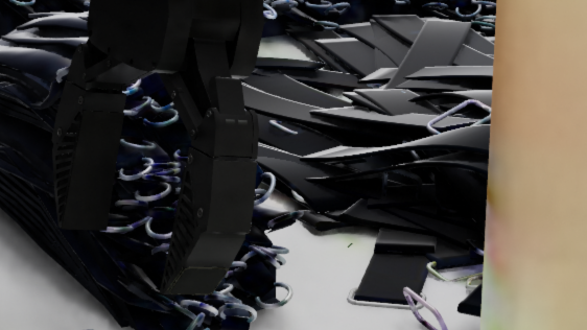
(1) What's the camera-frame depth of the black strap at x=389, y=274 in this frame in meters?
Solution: 1.46
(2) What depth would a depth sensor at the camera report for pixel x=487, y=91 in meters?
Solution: 1.65
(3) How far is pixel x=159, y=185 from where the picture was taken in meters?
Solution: 1.40
